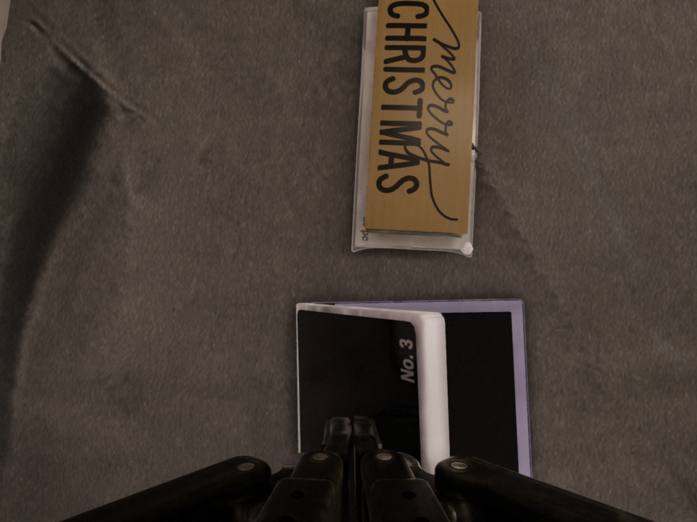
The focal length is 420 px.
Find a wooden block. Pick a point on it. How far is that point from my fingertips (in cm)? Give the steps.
Where the fingertips would meet: at (352, 445), depth ~ 15.4 cm
Wooden block: at (423, 41), depth ~ 21.7 cm
Forward = object depth - fingertip depth = 21.7 - 15.4 = 6.3 cm
Right of the fingertips ~ 3.7 cm
Down from the fingertips ~ -18.0 cm
Distance = sqrt(forward**2 + right**2 + down**2) = sqrt(6.3**2 + 3.7**2 + (-18.0)**2) = 19.4 cm
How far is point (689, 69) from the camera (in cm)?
23.6
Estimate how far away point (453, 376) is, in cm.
23.0
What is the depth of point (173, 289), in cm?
25.2
